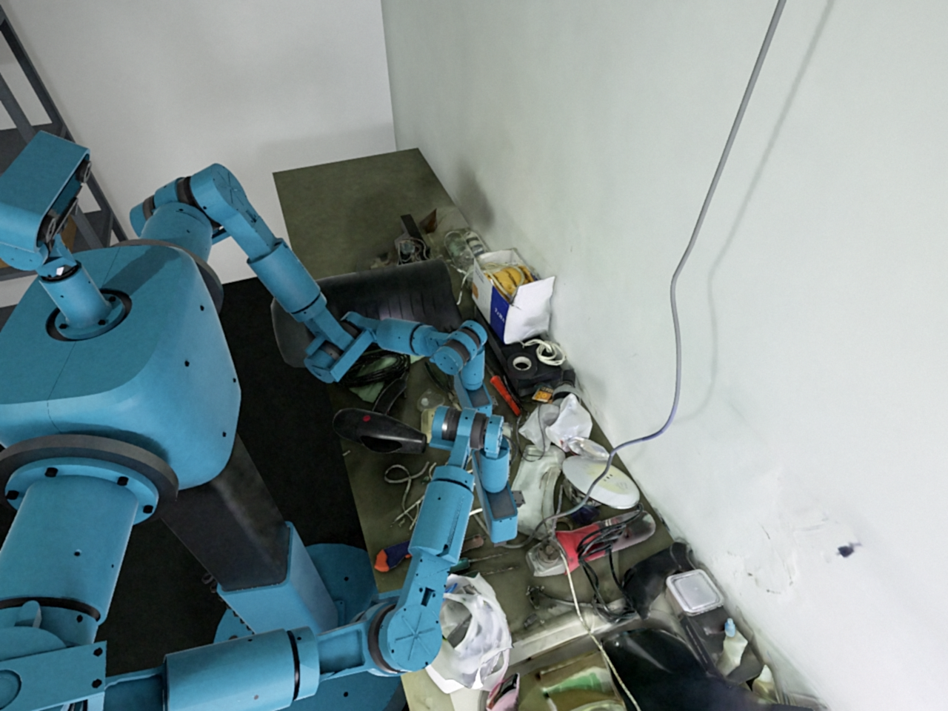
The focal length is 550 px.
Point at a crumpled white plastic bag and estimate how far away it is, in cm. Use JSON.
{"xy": [560, 421], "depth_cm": 132.4}
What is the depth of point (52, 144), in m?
0.549
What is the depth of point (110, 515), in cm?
56.2
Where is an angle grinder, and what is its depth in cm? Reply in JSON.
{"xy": [544, 554], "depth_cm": 108.9}
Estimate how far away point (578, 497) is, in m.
1.260
